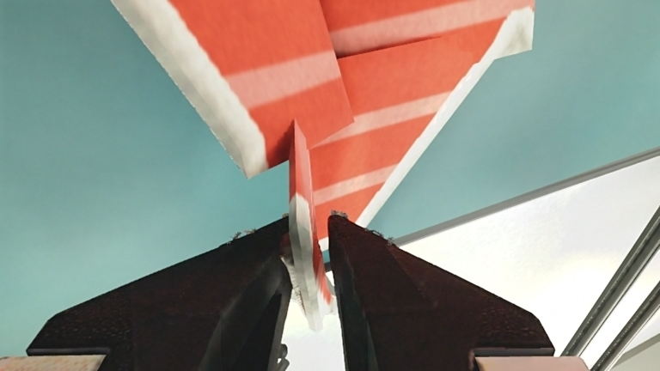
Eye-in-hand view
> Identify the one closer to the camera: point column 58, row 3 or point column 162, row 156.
point column 58, row 3
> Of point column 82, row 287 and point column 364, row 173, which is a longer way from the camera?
point column 82, row 287
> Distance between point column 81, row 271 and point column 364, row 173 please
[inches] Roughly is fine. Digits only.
6
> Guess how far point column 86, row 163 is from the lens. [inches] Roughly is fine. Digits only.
7
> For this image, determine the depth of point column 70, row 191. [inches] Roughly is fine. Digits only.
7
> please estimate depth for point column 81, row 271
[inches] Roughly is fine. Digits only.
8
